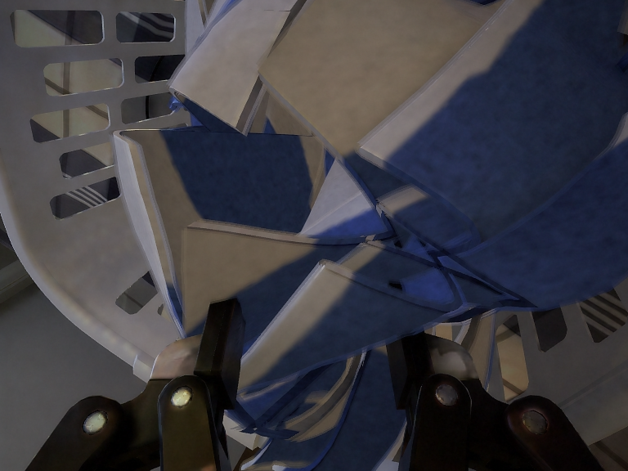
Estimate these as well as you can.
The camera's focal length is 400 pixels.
[INFO] distance camera to the point at 108,148 (m): 0.56
[INFO] foreground pick, the point at 522,364 vs the point at 408,423: point at 408,423
[INFO] range to the point at 517,293 (m): 0.11
[INFO] the point at 85,401 z-depth (m): 0.09
[INFO] measured depth of the point at 59,21 (m): 0.47
[INFO] the point at 129,345 observed depth (m): 0.33
